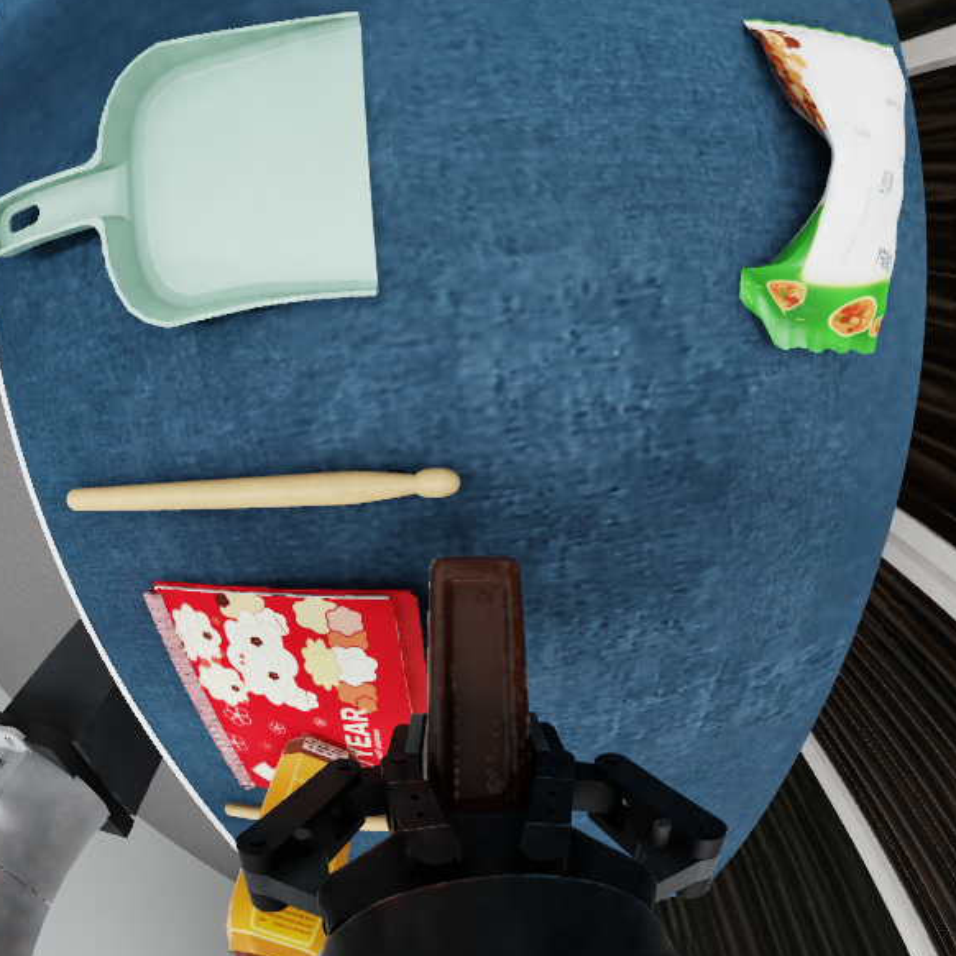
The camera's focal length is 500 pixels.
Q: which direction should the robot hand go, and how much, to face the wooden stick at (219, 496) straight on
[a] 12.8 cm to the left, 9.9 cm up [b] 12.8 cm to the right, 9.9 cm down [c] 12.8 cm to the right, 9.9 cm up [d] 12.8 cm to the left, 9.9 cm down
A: a
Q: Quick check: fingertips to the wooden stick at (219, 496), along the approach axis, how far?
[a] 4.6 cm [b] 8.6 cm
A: a
